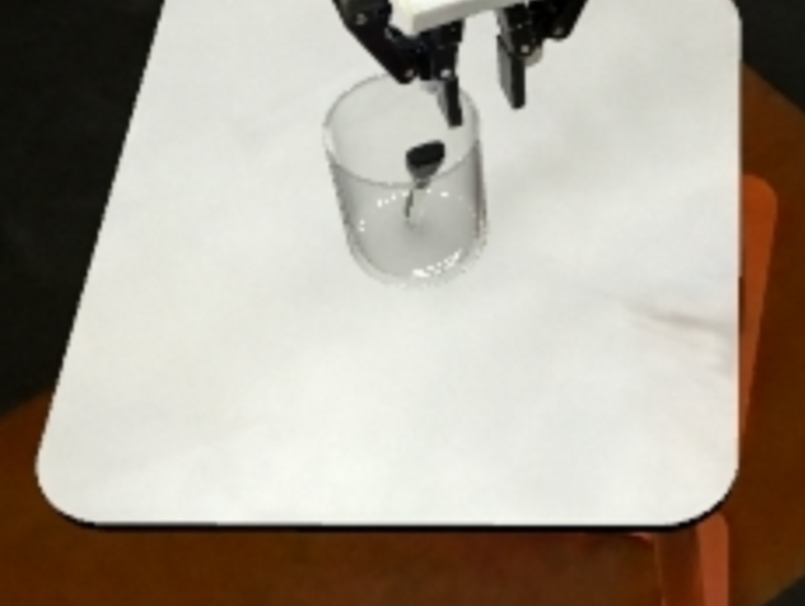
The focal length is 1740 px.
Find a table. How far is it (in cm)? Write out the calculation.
Position in the image: (239, 334)
Edge pixels: (38, 449), (737, 455)
Size in the image = sqrt((737 - 38)^2 + (455 - 449)^2) = 699 px
Physical size ≈ 35.8 cm
Depth = focal length * physical size / size in the image = 1740 * 35.8 / 699 = 89.1 cm
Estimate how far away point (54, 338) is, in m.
1.71
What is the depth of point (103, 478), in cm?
88.2
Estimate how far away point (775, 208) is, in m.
1.81
